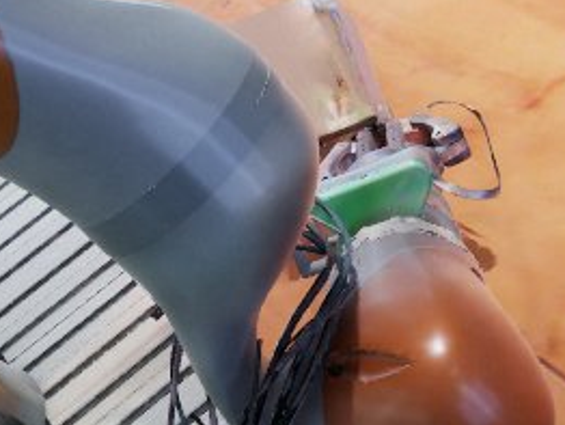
Prompt: Guess how far the spot at column 136, row 7 is from the lens. [cm]
Response: 65.5 cm.

Prompt: Depth of the spot at column 384, row 285 from the viewer? [cm]
Response: 75.7 cm.

Prompt: How much more distant from the viewpoint is the spot at column 22, row 281 than the spot at column 285, row 339? [cm]
Response: 53.5 cm.

Prompt: From the camera, how far is the spot at column 57, row 294? [cm]
Response: 124.3 cm.

Prompt: Depth to the spot at column 466, row 389, please. [cm]
Response: 69.0 cm.

Prompt: Can you estimate how far the spot at column 466, row 389 is from the spot at column 136, row 7? [cm]
Response: 25.7 cm.

Prompt: Where along the depth axis is the spot at column 331, row 65, counting from the camera? [cm]
Response: 107.8 cm.

Prompt: Please estimate how far the spot at column 22, row 281 lies from the spot at column 384, row 285. [cm]
Response: 60.7 cm.

